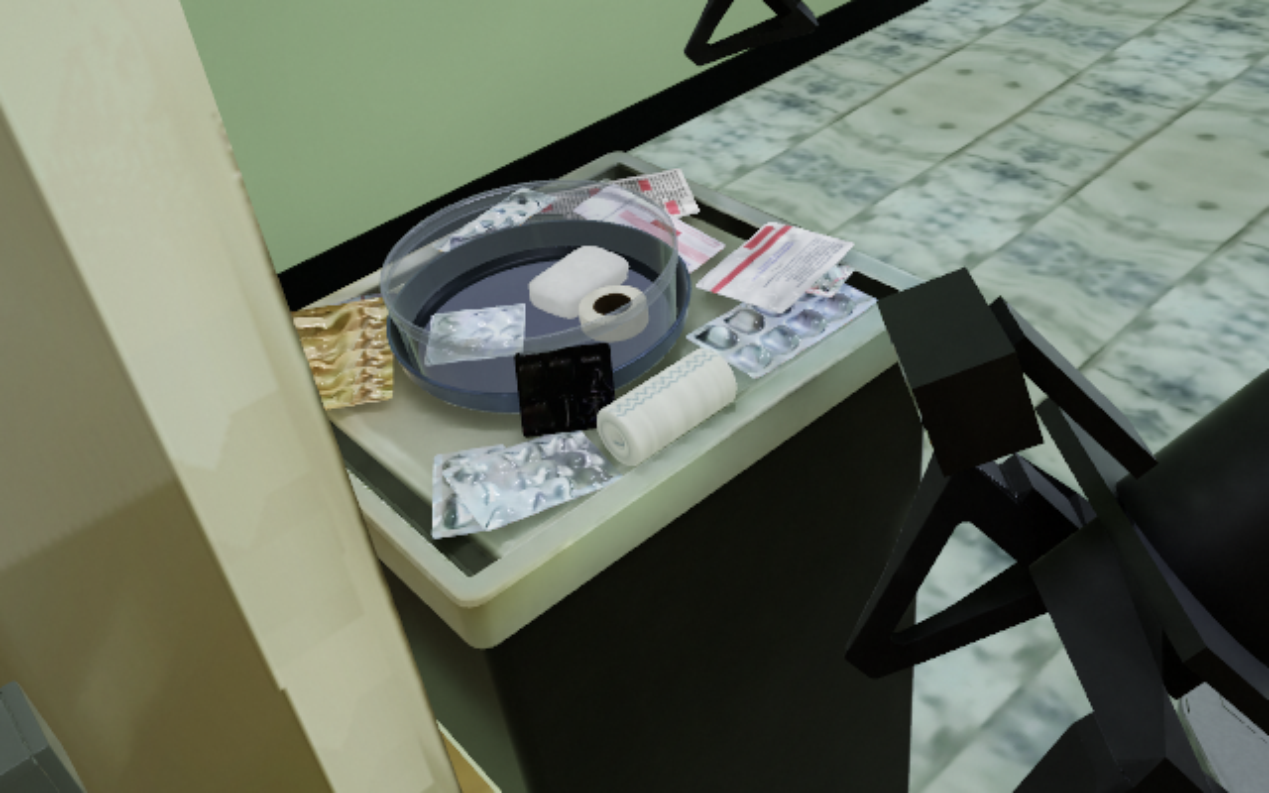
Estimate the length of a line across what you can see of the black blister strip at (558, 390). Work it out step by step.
Actual span ≈ 5.7 cm
Edge pixels: (517, 395), (614, 384)
Span in the image = √((614 - 517)² + (395 - 384)²) = 98 px
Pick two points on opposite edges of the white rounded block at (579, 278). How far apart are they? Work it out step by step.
Actual span ≈ 6.6 cm
Edge pixels: (539, 308), (615, 253)
Span in the image = √((615 - 539)² + (308 - 253)²) = 94 px
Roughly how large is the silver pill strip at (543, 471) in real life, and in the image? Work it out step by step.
Actual span ≈ 8.6 cm
Edge pixels: (462, 502), (600, 450)
Span in the image = √((600 - 462)² + (502 - 450)²) = 147 px
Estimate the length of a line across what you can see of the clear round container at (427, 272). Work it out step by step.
Actual span ≈ 19.4 cm
Edge pixels: (390, 318), (678, 248)
Span in the image = √((678 - 390)² + (318 - 248)²) = 296 px
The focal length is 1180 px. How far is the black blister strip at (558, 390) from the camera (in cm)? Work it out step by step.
Distance from the camera = focal length · actual span / span in the image = 1180 · 5.7 / 98 = 68.6 cm
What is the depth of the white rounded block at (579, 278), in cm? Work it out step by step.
Distance from the camera = focal length · actual span / span in the image = 1180 · 6.6 / 94 = 82.9 cm
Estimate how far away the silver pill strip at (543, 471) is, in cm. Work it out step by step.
Distance from the camera = focal length · actual span / span in the image = 1180 · 8.6 / 147 = 69.0 cm
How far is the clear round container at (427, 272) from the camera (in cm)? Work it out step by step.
Distance from the camera = focal length · actual span / span in the image = 1180 · 19.4 / 296 = 77.3 cm
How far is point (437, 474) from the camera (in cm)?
68.3
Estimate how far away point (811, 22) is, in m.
0.71
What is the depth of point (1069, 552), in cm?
28.6
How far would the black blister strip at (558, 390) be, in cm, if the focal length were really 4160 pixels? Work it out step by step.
Distance from the camera = focal length · actual span / span in the image = 4160 · 5.7 / 98 = 242.0 cm
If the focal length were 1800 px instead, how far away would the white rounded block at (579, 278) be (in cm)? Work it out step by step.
Distance from the camera = focal length · actual span / span in the image = 1800 · 6.6 / 94 = 126.4 cm
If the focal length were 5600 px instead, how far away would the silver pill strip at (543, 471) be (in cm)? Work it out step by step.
Distance from the camera = focal length · actual span / span in the image = 5600 · 8.6 / 147 = 327.6 cm
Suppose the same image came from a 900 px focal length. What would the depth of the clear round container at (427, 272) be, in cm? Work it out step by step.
Distance from the camera = focal length · actual span / span in the image = 900 · 19.4 / 296 = 59.0 cm
